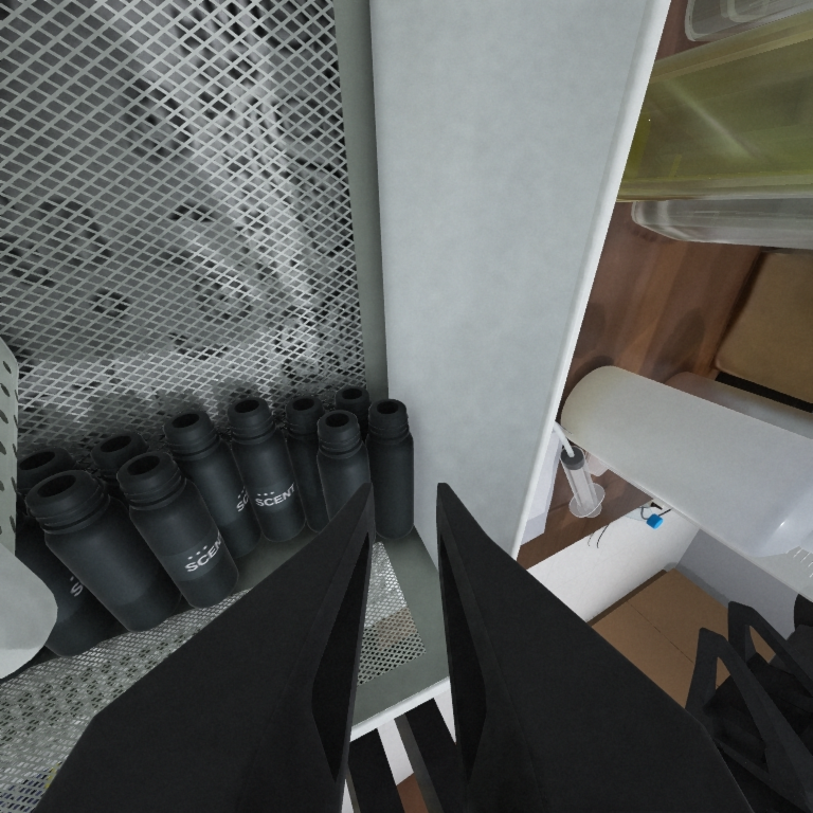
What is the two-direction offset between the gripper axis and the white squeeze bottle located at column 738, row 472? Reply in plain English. You'd move 18.4 cm right and 4.5 cm down.
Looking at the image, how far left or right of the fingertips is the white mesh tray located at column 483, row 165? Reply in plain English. Something like 1.7 cm right.
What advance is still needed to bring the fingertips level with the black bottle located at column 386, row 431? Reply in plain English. The black bottle located at column 386, row 431: 4.5 cm.
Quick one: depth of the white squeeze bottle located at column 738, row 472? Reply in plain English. Somewhere near 18.9 cm.
